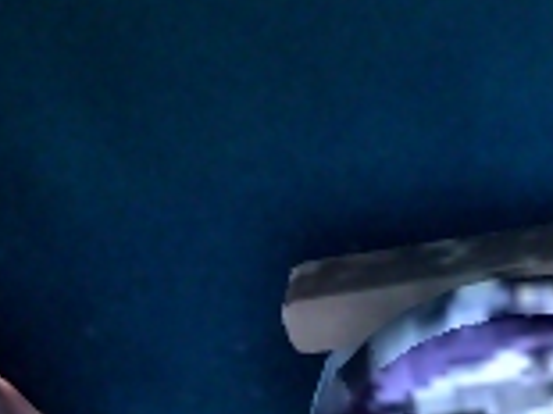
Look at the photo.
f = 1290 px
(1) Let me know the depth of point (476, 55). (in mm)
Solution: Point (476, 55) sits about 128 millimetres away.
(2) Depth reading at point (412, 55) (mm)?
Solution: 129 millimetres.
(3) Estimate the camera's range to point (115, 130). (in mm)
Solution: It's 137 millimetres away.
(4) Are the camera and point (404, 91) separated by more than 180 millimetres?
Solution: no
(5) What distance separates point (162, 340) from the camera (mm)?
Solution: 149 millimetres from the camera.
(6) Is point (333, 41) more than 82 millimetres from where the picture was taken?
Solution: yes
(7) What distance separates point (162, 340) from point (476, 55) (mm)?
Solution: Approximately 49 millimetres.
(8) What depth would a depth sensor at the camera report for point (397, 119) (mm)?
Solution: Roughly 132 millimetres from the viewpoint.
